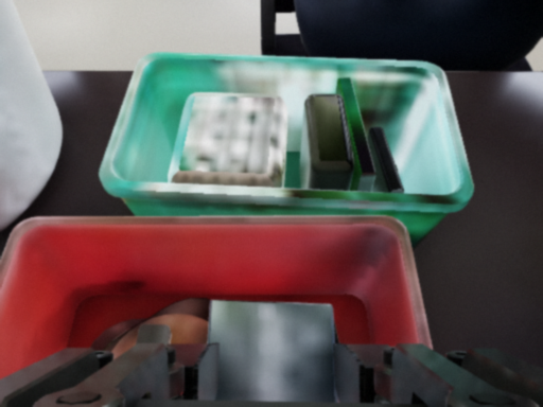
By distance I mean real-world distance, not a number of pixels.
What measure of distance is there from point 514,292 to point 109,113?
24.6 cm

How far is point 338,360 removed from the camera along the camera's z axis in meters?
0.141

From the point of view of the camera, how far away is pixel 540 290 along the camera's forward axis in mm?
220

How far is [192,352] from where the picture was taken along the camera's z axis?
123mm

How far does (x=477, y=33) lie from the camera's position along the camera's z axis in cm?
64.5

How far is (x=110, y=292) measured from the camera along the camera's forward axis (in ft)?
0.706

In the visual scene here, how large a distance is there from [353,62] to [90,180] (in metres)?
0.154

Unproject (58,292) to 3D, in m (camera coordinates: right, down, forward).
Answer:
(-0.091, 0.038, 0.199)

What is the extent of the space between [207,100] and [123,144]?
0.138ft

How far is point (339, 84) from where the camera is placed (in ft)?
0.731

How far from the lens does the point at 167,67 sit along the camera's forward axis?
232 millimetres

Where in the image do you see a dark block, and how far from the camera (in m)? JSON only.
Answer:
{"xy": [320, 136], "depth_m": 0.201}

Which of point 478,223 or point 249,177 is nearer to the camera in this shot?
point 249,177

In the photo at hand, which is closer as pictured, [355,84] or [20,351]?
[20,351]

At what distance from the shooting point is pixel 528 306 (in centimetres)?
21.5

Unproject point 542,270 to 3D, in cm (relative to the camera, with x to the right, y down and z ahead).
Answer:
(13.1, 3.3, 22.6)

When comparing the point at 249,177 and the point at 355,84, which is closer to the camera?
the point at 249,177

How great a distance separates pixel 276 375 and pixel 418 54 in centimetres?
62.5
